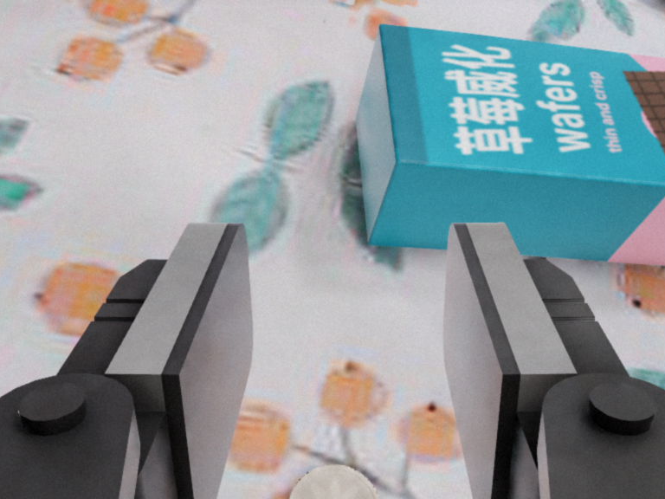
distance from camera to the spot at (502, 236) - 94 mm
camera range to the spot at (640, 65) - 237 mm
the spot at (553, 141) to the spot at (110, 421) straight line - 179 mm
